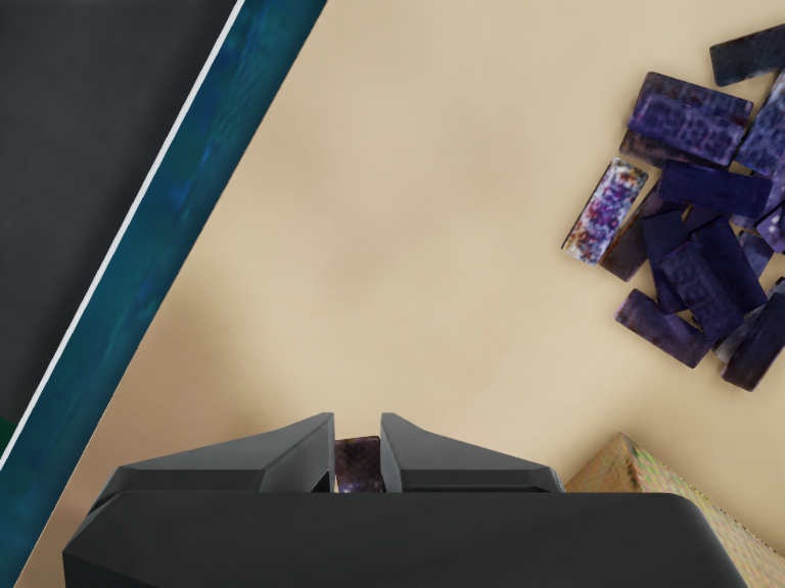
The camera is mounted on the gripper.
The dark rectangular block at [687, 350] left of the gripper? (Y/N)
N
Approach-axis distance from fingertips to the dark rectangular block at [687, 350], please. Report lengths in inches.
2.2 in
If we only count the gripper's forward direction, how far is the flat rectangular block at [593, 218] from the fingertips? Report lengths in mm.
56 mm
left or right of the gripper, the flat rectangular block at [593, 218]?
Right
